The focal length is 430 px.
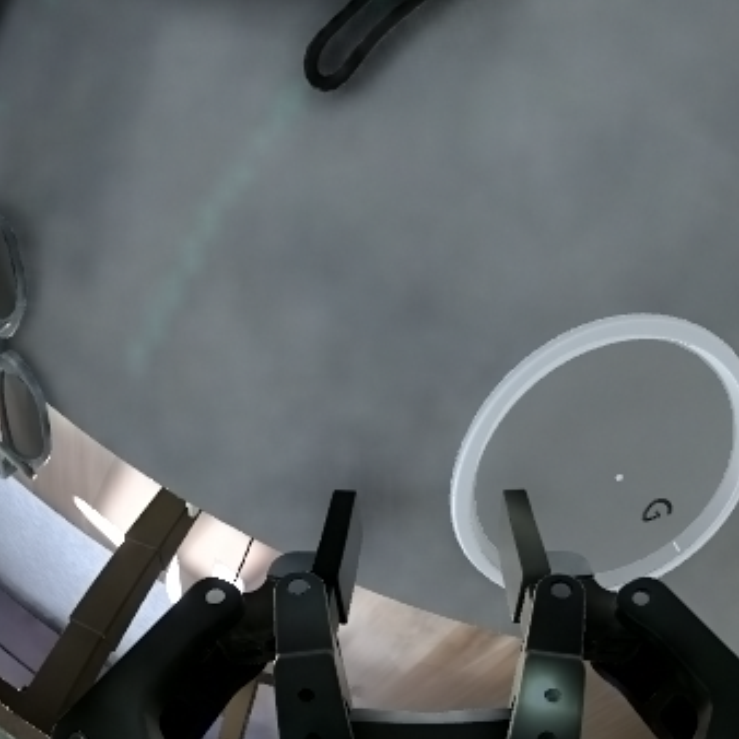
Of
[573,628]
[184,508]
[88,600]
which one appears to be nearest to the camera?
[573,628]

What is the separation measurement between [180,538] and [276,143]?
2.267 ft

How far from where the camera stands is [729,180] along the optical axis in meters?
0.087

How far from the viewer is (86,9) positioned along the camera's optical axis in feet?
0.307

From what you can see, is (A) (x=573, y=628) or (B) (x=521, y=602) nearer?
(A) (x=573, y=628)

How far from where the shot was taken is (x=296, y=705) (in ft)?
0.186

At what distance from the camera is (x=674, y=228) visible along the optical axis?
97mm

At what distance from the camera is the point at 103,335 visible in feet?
0.447

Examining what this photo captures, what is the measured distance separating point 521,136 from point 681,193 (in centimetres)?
5.1

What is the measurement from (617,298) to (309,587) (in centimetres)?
11.1

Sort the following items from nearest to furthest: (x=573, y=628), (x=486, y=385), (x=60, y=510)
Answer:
1. (x=573, y=628)
2. (x=486, y=385)
3. (x=60, y=510)

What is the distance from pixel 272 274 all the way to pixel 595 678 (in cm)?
172.7

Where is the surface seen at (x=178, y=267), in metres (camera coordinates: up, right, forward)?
(0.031, -0.060, 0.123)

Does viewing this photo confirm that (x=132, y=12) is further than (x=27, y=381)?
No

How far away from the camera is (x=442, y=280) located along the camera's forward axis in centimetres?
11.3

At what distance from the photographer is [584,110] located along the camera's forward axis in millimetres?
90

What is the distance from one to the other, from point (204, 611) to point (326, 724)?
0.040 metres

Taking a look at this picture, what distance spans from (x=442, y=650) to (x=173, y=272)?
132.8 cm

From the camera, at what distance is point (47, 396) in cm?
15.3

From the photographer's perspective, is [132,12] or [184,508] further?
[184,508]

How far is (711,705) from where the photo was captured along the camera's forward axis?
42mm

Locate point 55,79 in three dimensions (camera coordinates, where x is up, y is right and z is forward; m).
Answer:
(0.103, -0.122, 0.104)

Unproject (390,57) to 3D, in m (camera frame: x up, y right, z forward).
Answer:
(0.083, 0.003, 0.093)
